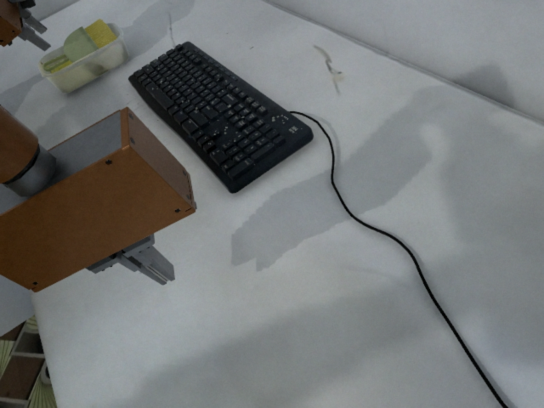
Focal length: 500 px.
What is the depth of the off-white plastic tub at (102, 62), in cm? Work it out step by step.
True size: about 16.8 cm
Edges: (47, 78), (123, 38)
Size in the image = sqrt((123 - 47)^2 + (78 - 38)^2) = 86 px
Distance from the camera = focal length * true size / size in the image = 500 * 16.8 / 86 = 97.7 cm
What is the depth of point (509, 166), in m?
0.550
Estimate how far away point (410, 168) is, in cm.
59.2
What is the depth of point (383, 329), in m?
0.463
